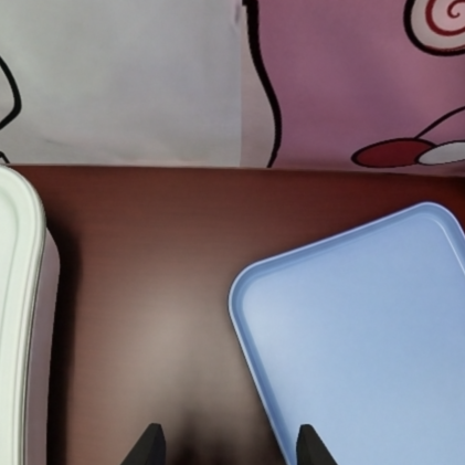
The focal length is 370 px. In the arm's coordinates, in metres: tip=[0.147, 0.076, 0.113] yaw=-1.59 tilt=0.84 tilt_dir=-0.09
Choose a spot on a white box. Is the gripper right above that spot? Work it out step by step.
White box: at (31, 460)
Spot straight below the gripper: (218, 398)
Error right in the image ≈ -0.115 m
Error up in the image ≈ -0.050 m
Image right, in the arm's axes = (cos(yaw), sin(yaw)) = (cos(-1.59), sin(-1.59)) = (-0.019, -1.000)
Image up, in the arm's axes = (-sin(yaw), cos(yaw)) = (1.000, -0.019)
Move = error right × image right + error up × image up = -0.115 × (-0.019, -1.000) + (-0.050) × (1.000, -0.019) = (-0.048, 0.116) m
Goal = tip + move = (0.147, 0.076) + (-0.048, 0.116) = (0.099, 0.192) m
Distance to move = √((-0.048)² + 0.116²) = 0.126 m
Lined up (within 0.02 m)? 0.126 ≥ 0.02, so no
